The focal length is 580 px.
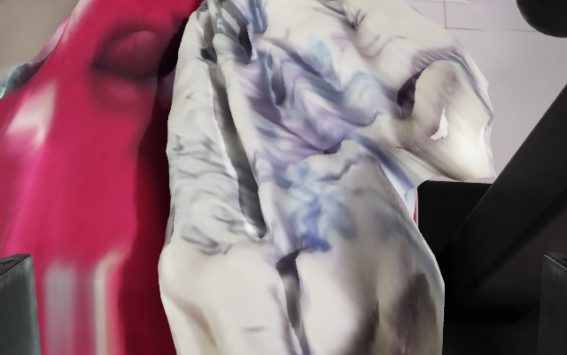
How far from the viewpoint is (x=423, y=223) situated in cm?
141.3

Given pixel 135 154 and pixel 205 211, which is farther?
pixel 135 154

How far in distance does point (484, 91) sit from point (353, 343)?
8.1 cm

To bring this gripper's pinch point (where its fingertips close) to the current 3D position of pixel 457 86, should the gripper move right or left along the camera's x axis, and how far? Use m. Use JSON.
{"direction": "right", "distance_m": 0.044}

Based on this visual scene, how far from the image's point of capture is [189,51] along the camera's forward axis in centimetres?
17.6

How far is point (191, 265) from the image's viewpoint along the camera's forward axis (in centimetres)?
13.7

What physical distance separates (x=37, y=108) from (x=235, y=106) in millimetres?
75

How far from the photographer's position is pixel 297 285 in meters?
0.137

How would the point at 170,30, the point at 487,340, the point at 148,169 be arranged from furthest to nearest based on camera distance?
the point at 487,340
the point at 170,30
the point at 148,169

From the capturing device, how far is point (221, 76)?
0.168 meters

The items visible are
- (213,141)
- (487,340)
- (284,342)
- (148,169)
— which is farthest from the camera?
(487,340)

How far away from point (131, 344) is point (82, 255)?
1.19 inches

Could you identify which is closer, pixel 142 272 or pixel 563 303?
pixel 563 303

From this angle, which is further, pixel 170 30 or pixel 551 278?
pixel 170 30

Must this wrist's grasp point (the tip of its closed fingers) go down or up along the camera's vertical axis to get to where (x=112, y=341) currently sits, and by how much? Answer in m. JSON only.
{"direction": "down", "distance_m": 0.024}

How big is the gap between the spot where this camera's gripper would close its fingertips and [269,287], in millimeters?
13

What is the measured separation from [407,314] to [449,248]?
3.902 ft

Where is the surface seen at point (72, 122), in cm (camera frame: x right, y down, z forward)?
(-6.8, -1.8, 18.6)

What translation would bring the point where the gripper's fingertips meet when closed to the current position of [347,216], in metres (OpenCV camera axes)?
(0.014, -0.015, 0.012)

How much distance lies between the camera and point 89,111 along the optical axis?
0.618 feet

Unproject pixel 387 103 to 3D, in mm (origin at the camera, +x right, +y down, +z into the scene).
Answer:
(27, -19, 149)

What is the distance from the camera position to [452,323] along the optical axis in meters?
1.304

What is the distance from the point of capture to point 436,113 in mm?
144

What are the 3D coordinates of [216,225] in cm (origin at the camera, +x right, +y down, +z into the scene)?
(-1.7, 1.2, 14.5)

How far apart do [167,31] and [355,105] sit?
0.089 metres

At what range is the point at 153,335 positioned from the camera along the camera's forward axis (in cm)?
17.2

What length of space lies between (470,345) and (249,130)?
1270mm
